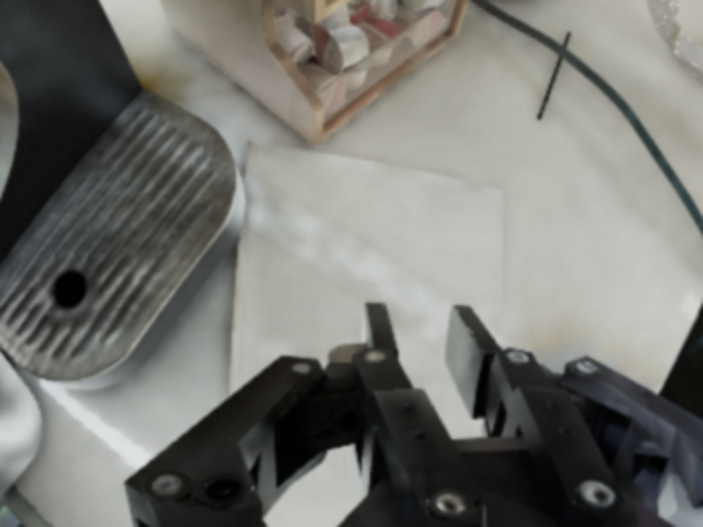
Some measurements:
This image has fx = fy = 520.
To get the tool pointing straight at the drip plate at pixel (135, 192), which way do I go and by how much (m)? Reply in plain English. 0.150 m to the left and 0.026 m up to line up with the drip plate.
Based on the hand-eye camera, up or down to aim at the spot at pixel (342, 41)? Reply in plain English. Head up to aim at the spot at pixel (342, 41).
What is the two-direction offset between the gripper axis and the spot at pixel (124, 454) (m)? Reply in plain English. Move the gripper 0.161 m to the left and 0.135 m down.
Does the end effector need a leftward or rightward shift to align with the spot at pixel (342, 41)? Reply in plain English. Left.
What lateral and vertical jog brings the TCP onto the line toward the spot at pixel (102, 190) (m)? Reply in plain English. 0.175 m to the left and 0.028 m up, then it's aligned.
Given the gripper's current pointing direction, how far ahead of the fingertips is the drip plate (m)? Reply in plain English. Still 0.166 m.
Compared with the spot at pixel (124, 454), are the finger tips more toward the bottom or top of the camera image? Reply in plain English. The finger tips are nearer the top of the camera image than the spot at pixel (124, 454).
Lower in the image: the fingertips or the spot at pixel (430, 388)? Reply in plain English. In the image, the spot at pixel (430, 388) appears lower than the fingertips.
